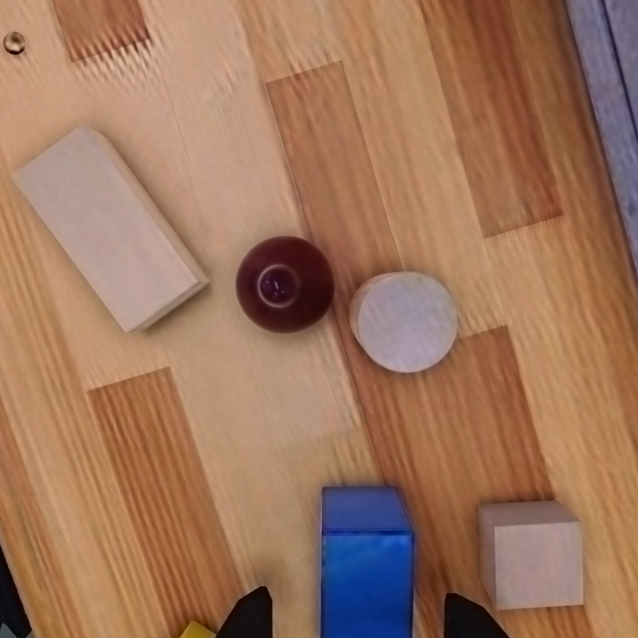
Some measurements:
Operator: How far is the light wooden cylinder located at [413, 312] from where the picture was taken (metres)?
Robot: 0.118 m
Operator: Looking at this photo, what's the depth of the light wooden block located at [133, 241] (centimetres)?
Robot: 13.1 cm
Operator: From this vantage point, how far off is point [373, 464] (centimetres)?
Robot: 15.3 cm
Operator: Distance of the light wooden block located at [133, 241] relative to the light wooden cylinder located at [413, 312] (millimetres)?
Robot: 89 mm
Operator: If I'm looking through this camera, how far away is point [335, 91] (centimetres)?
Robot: 14.2 cm
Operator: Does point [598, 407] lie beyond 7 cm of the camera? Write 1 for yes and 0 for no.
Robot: 1
